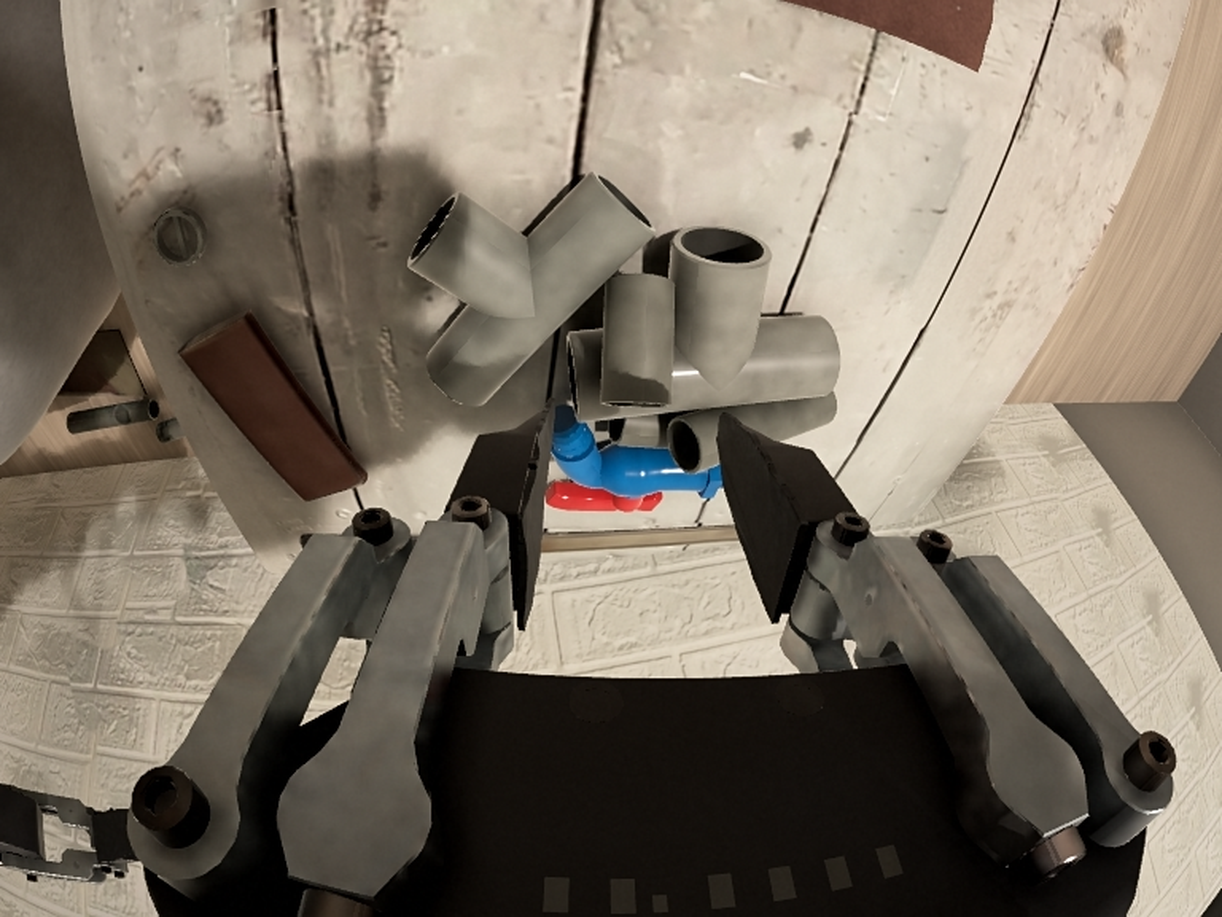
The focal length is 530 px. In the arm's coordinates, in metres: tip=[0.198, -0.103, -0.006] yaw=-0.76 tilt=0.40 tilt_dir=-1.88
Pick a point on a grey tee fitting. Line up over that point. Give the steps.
Grey tee fitting: at (516, 317)
Spot straight below the gripper: (615, 356)
Offset right in the picture ≈ -0.027 m
Offset up in the picture ≈ 0.007 m
Picture right, in the arm's axes = (cos(yaw), sin(yaw)) = (cos(-0.76), sin(-0.76)) = (0.725, -0.689)
Picture up, in the arm's axes = (-sin(yaw), cos(yaw)) = (0.689, 0.725)
Move = offset right × picture right + offset up × picture up = -0.027 × (0.725, -0.689) + 0.007 × (0.689, 0.725) = (-0.015, 0.024) m
Target = tip + move = (0.198, -0.103) + (-0.015, 0.024) = (0.183, -0.079) m
Length of the move = √((-0.015)² + 0.024²) = 0.028 m
Lined up before moving (within 0.02 m)? 0.028 ≥ 0.02, so no
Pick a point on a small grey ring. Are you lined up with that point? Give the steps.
Small grey ring: at (158, 242)
Spot straight below the gripper: (615, 356)
Offset right in the picture ≈ -0.148 m
Offset up in the picture ≈ 0.043 m
Picture right, in the arm's axes = (cos(yaw), sin(yaw)) = (cos(-0.76), sin(-0.76)) = (0.725, -0.689)
Picture up, in the arm's axes = (-sin(yaw), cos(yaw)) = (0.689, 0.725)
Move = offset right × picture right + offset up × picture up = -0.148 × (0.725, -0.689) + 0.043 × (0.689, 0.725) = (-0.078, 0.133) m
Target = tip + move = (0.198, -0.103) + (-0.078, 0.133) = (0.120, 0.030) m
Length of the move = √((-0.078)² + 0.133²) = 0.154 m
Lined up (within 0.02 m)? 0.154 ≥ 0.02, so no
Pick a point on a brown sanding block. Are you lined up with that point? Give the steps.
Brown sanding block: at (223, 366)
Spot straight below the gripper: (615, 356)
Offset right in the picture ≈ -0.139 m
Offset up in the picture ≈ -0.009 m
Picture right, in the arm's axes = (cos(yaw), sin(yaw)) = (cos(-0.76), sin(-0.76)) = (0.725, -0.689)
Picture up, in the arm's axes = (-sin(yaw), cos(yaw)) = (0.689, 0.725)
Move = offset right × picture right + offset up × picture up = -0.139 × (0.725, -0.689) + (-0.009) × (0.689, 0.725) = (-0.107, 0.089) m
Target = tip + move = (0.198, -0.103) + (-0.107, 0.089) = (0.091, -0.014) m
Length of the move = √((-0.107)² + 0.089²) = 0.139 m
Lined up (within 0.02 m)? 0.139 ≥ 0.02, so no
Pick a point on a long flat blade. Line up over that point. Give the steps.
Long flat blade: at (556, 540)
Spot straight below the gripper: (615, 356)
Offset right in the picture ≈ -0.015 m
Offset up in the picture ≈ -0.145 m
Picture right, in the arm's axes = (cos(yaw), sin(yaw)) = (cos(-0.76), sin(-0.76)) = (0.725, -0.689)
Picture up, in the arm's axes = (-sin(yaw), cos(yaw)) = (0.689, 0.725)
Move = offset right × picture right + offset up × picture up = -0.015 × (0.725, -0.689) + (-0.145) × (0.689, 0.725) = (-0.111, -0.095) m
Target = tip + move = (0.198, -0.103) + (-0.111, -0.095) = (0.087, -0.198) m
Length of the move = √((-0.111)² + (-0.095)²) = 0.146 m
Lined up before moving (within 0.02 m)? 0.146 ≥ 0.02, so no
